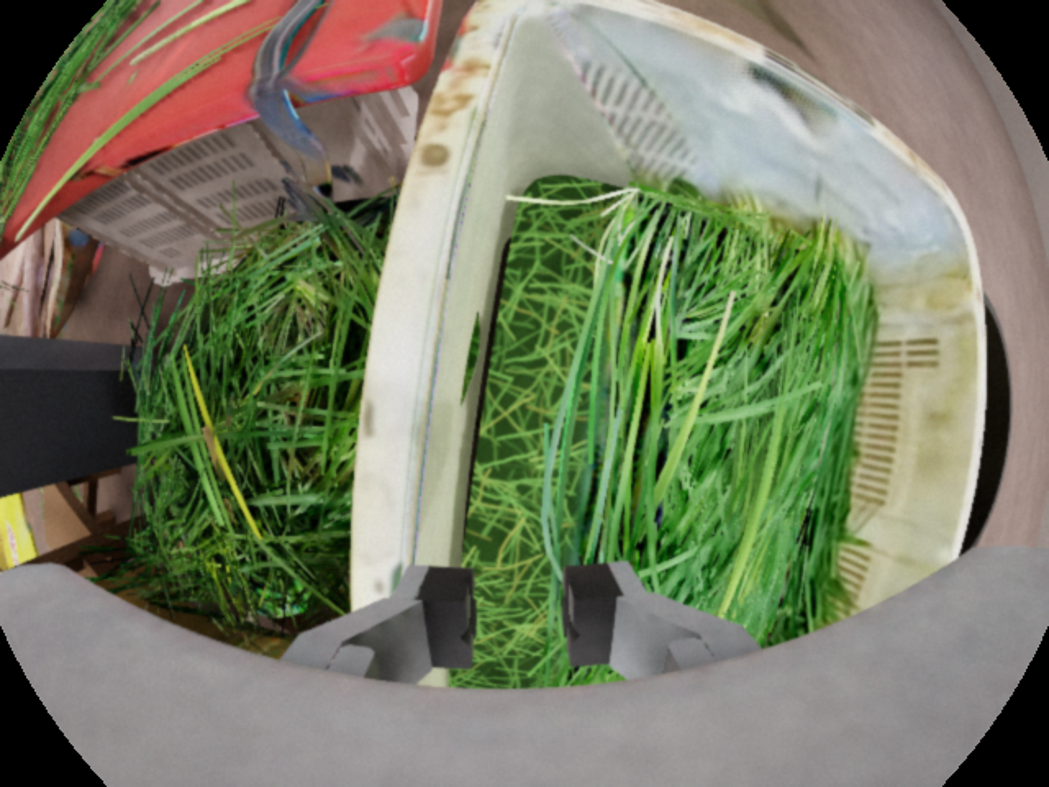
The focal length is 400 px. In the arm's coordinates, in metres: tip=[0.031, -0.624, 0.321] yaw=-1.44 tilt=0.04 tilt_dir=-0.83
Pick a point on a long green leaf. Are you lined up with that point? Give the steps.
Long green leaf: at (671, 466)
Going straight down, the gripper lands at: (503, 438)
Offset right in the picture ≈ 0.143 m
Offset up in the picture ≈ -0.025 m
Picture right, in the arm's axes = (cos(yaw), sin(yaw)) = (cos(-1.44), sin(-1.44)) = (0.130, -0.991)
Picture up, in the arm's axes = (-sin(yaw), cos(yaw)) = (0.991, 0.130)
Move = offset right × picture right + offset up × picture up = 0.143 × (0.130, -0.991) + (-0.025) × (0.991, 0.130) = (-0.006, -0.145) m
Goal = tip + move = (0.031, -0.624) + (-0.006, -0.145) = (0.025, -0.769) m
Distance to move = √((-0.006)² + (-0.145)²) = 0.145 m
Lined up (within 0.02 m)? 0.145 ≥ 0.02, so no
